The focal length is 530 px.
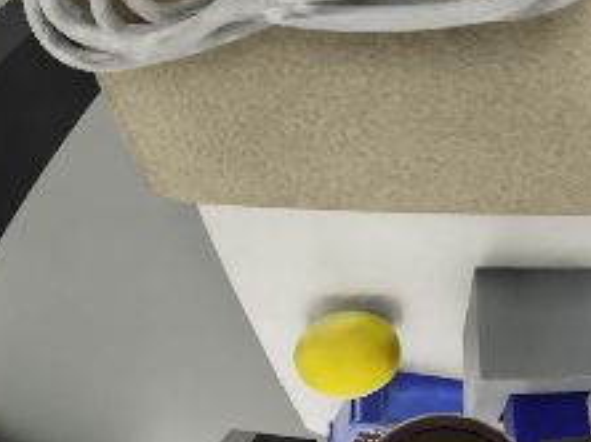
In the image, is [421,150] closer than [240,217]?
Yes

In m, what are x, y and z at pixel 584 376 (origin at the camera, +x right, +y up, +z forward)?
(0.154, -0.092, 0.256)

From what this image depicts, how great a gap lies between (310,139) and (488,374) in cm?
16.2

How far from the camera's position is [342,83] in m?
0.19

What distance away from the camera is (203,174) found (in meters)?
0.25

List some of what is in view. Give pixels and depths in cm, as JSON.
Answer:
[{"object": "grey box", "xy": [563, 315], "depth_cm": 28.5}, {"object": "yellow lemon", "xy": [363, 350], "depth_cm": 33.9}]

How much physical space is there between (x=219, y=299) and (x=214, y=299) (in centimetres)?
2.3

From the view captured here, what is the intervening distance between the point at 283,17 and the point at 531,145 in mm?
113

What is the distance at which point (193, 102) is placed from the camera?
0.21m

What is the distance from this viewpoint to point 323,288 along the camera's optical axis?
369 millimetres

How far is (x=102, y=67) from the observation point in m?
0.19

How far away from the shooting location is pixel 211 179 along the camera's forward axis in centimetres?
24.7

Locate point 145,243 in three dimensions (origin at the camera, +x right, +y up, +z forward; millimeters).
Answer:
(-510, -83, 1760)

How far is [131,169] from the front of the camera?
1493mm

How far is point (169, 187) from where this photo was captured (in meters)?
0.26

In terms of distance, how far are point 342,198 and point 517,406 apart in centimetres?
16.2

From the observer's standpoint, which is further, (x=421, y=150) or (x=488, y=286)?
(x=488, y=286)
